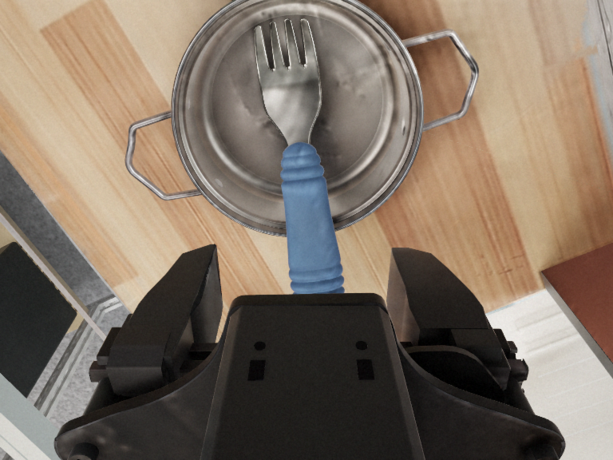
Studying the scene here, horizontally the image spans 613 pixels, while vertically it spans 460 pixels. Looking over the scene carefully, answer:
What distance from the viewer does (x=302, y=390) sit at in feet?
0.241

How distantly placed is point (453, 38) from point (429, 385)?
0.142 m

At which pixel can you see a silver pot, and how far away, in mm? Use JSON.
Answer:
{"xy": [368, 75], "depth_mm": 225}

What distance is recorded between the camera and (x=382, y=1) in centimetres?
21.3

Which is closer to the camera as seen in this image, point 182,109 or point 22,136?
point 182,109

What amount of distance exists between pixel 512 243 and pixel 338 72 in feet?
0.403

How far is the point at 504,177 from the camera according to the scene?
9.83 inches

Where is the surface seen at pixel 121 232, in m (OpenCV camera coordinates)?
(-0.090, 0.001, 0.259)

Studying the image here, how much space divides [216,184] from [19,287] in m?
0.705

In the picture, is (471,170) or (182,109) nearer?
(182,109)

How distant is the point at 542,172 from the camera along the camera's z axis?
9.80 inches

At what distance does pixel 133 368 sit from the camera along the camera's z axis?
11.3 centimetres

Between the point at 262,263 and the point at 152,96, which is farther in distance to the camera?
the point at 262,263

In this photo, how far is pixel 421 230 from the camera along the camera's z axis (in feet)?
0.859

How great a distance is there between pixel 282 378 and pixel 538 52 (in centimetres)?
20.3

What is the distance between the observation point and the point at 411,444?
6.6 cm

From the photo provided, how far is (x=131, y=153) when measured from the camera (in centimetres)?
21.4

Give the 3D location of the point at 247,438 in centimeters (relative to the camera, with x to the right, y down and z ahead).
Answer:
(-0.7, 2.6, 6.6)

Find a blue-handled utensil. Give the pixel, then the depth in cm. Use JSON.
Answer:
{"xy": [315, 224], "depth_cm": 21.4}
